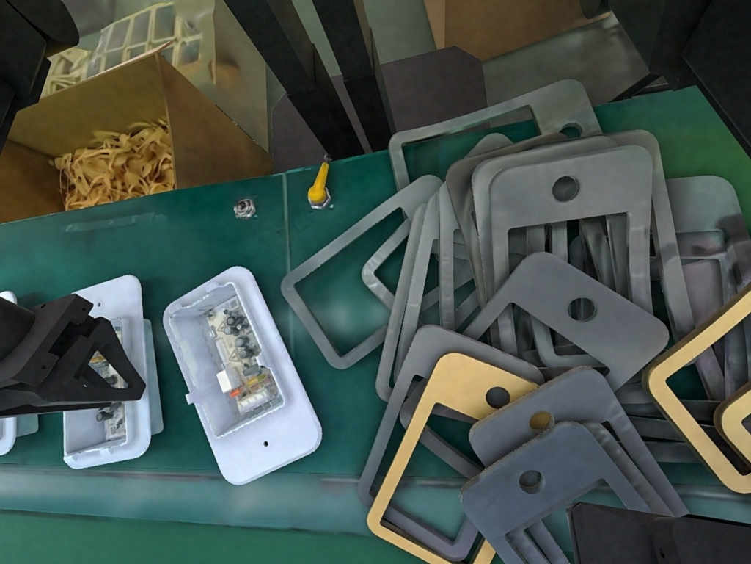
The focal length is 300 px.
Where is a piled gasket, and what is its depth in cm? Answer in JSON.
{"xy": [447, 311], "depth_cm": 24.3}
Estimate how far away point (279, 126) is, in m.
0.884
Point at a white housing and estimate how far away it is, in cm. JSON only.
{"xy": [237, 366], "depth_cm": 28.4}
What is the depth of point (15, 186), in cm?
82.1
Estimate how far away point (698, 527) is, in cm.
9.0
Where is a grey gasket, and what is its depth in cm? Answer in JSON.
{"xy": [598, 171], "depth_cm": 19.2}
